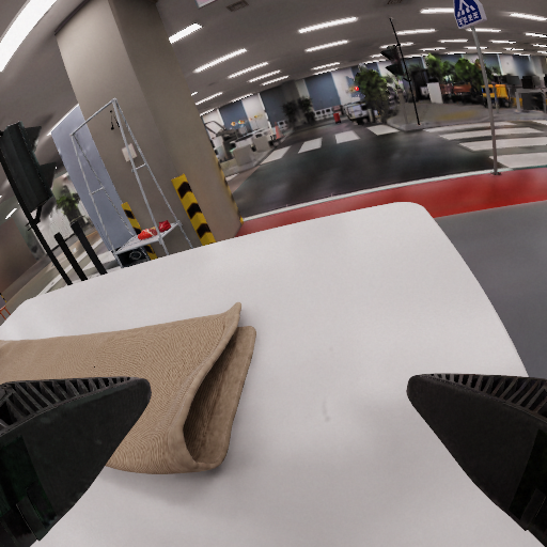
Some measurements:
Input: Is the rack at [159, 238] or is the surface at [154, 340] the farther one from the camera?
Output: The rack at [159, 238]
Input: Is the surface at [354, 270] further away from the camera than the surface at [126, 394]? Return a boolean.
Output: True
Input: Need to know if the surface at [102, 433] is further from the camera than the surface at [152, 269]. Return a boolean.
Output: False
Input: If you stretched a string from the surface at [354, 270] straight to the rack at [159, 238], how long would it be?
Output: 189.0 cm
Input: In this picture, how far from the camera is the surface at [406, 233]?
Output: 29.5 cm
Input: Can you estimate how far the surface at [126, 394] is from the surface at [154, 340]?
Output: 20.5 cm
